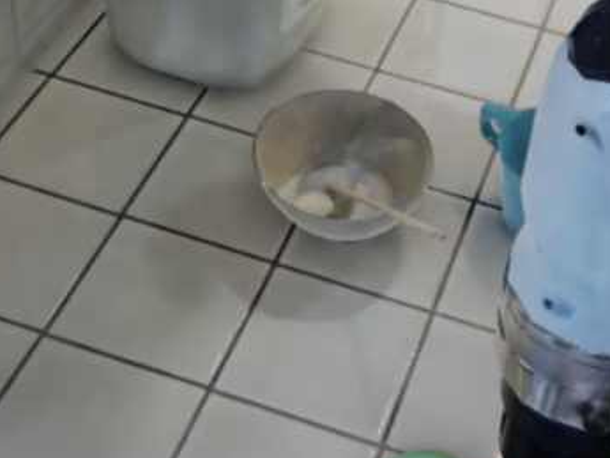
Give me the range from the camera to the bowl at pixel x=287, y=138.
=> about 89.7 centimetres
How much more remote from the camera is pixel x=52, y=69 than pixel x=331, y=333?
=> about 16.2 centimetres
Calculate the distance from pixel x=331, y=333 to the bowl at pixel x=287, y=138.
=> about 15.1 centimetres
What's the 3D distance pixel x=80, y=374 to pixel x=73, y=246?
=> about 10.6 centimetres
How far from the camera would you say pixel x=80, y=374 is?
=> about 79.1 centimetres
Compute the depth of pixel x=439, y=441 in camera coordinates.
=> about 77.3 centimetres
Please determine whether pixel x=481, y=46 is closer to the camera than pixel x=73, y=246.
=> nope
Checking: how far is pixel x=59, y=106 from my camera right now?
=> about 95.8 centimetres
